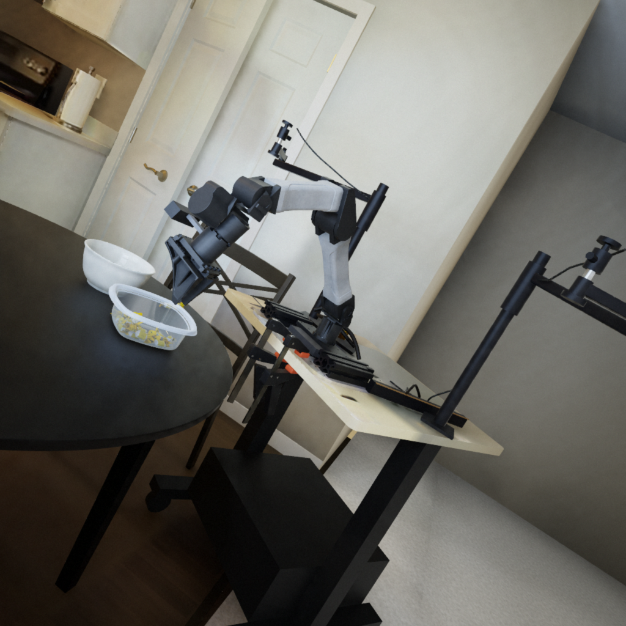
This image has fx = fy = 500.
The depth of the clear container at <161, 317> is 1.08 meters.
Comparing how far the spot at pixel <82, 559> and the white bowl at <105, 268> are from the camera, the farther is the spot at pixel <82, 559>.
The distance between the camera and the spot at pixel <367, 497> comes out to 1.33 meters.
